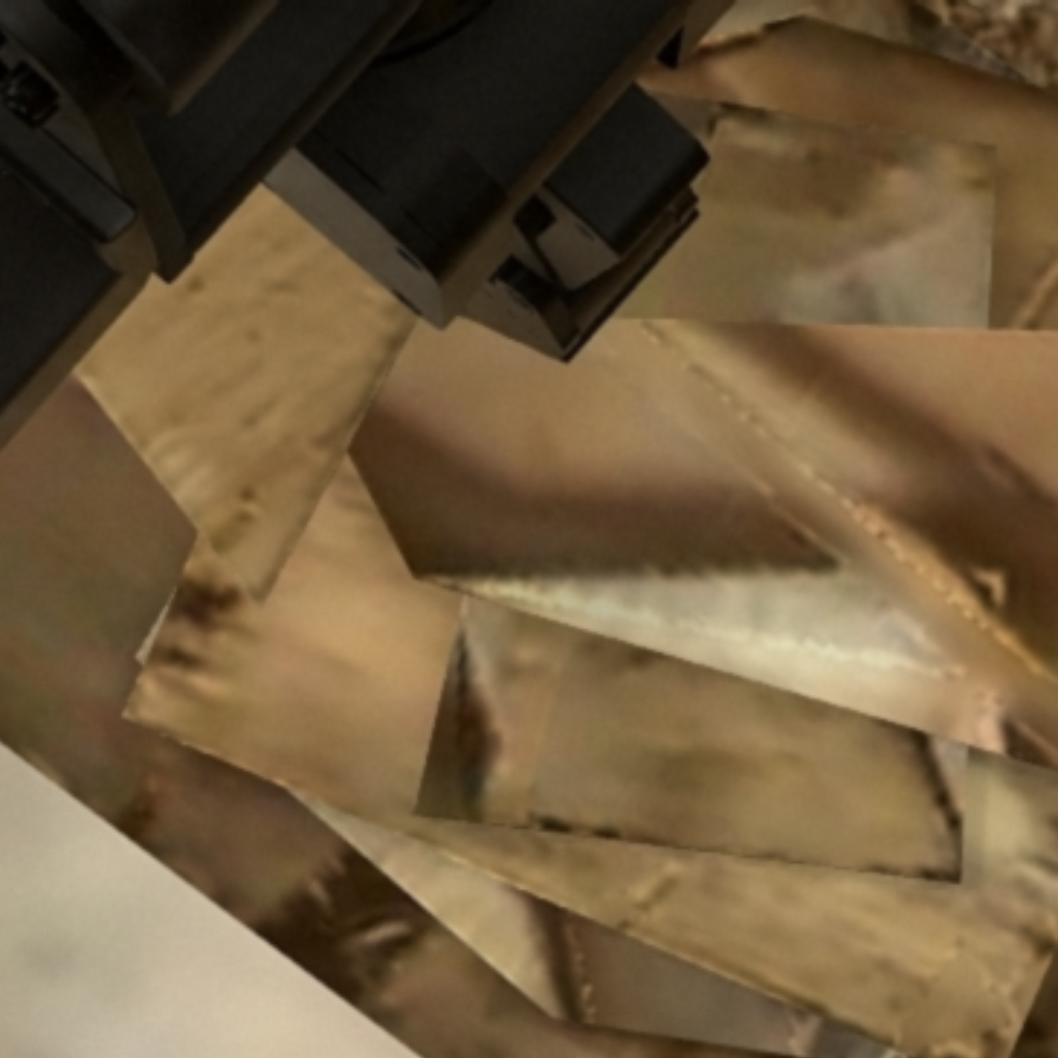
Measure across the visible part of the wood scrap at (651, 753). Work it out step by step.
Physical span ≈ 7.7 cm
Edge pixels: (437, 704), (961, 825)
Apparent span = √((961 - 437)² + (825 - 704)²) = 538 px
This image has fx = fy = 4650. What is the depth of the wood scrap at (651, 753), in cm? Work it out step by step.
Depth = focal length × physical span / apparent span = 4650 × 7.7 / 538 = 66.6 cm
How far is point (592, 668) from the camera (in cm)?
66.8
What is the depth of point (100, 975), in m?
0.65
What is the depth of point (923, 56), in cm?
67.9
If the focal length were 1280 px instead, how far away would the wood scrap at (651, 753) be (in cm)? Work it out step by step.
Depth = focal length × physical span / apparent span = 1280 × 7.7 / 538 = 18.3 cm
